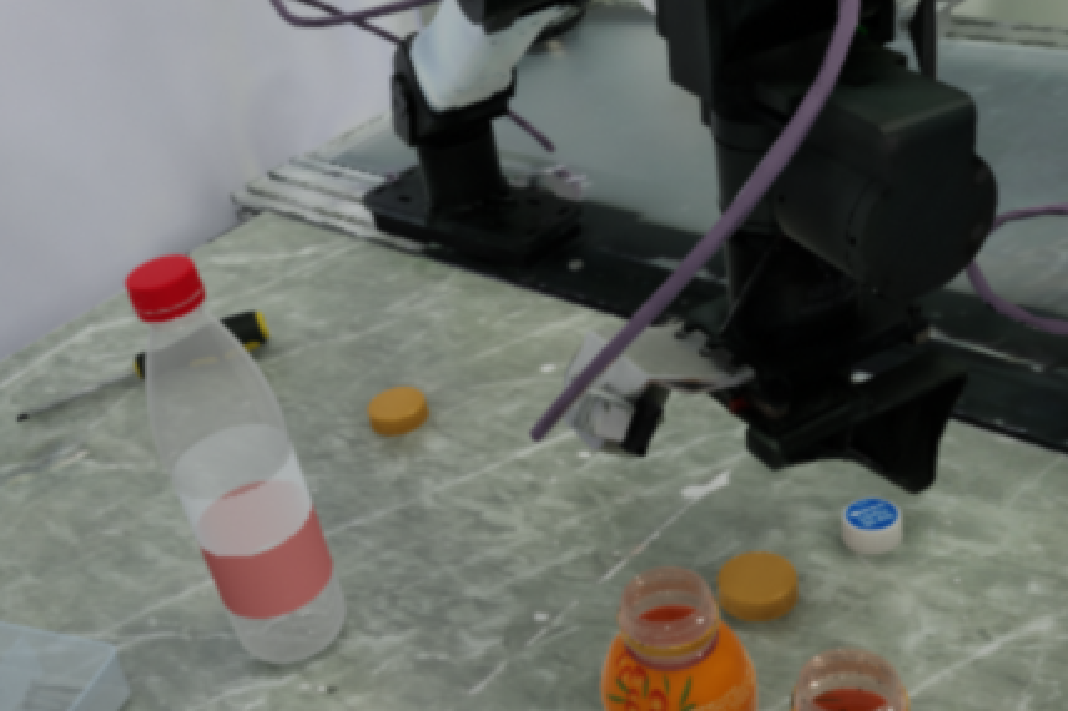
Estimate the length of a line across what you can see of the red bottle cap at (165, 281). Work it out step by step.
True size ≈ 3.2 cm
Edge pixels: (129, 297), (195, 269)
Apparent size = √((195 - 129)² + (297 - 269)²) = 72 px
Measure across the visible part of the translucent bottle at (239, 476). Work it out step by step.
True size ≈ 6.1 cm
Edge pixels: (180, 500), (296, 454)
Apparent size = √((296 - 180)² + (500 - 454)²) = 125 px
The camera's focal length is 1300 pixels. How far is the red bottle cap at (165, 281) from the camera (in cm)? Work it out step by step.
Distance = focal length · true size / apparent size = 1300 · 3.2 / 72 = 57.8 cm
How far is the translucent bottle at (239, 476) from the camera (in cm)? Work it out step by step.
Distance = focal length · true size / apparent size = 1300 · 6.1 / 125 = 63.4 cm
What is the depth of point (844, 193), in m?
0.46
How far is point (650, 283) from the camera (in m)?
0.94
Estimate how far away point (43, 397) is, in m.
1.01
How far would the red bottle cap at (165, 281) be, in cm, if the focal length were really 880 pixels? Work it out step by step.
Distance = focal length · true size / apparent size = 880 · 3.2 / 72 = 39.1 cm
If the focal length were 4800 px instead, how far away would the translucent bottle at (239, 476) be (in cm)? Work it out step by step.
Distance = focal length · true size / apparent size = 4800 · 6.1 / 125 = 234.2 cm
